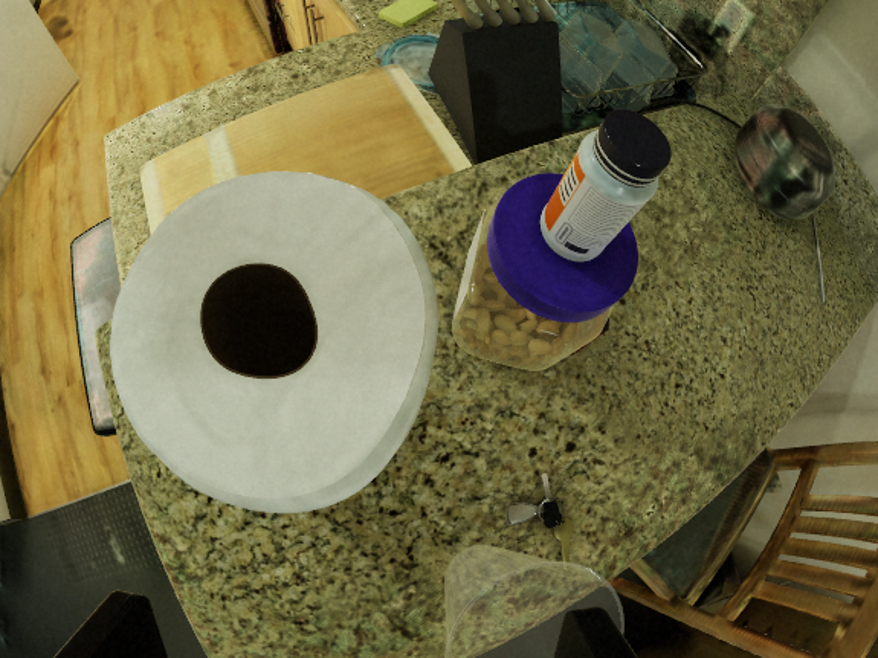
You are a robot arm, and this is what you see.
* **the spot at pixel <504, 519> depth (from camera):** 38.9cm
* **the spot at pixel <533, 217> forward separation from the jaw tips along the tool axis:** 23.0cm
* **gripper-frame offset to the white paper towel roll at <318, 332>:** 1.8cm to the left, 5.1cm up, 8.8cm forward
